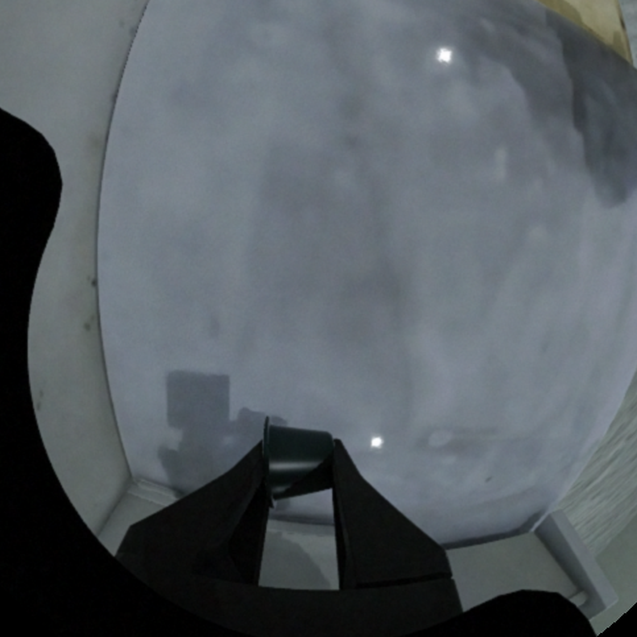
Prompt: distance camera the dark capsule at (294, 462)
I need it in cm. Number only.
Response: 10.3

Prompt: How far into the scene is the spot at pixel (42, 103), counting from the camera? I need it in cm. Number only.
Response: 8.3

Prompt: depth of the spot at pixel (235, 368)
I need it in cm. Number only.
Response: 19.6

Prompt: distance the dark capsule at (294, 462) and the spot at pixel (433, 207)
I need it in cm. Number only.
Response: 14.6

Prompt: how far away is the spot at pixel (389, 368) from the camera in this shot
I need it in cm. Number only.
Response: 19.3

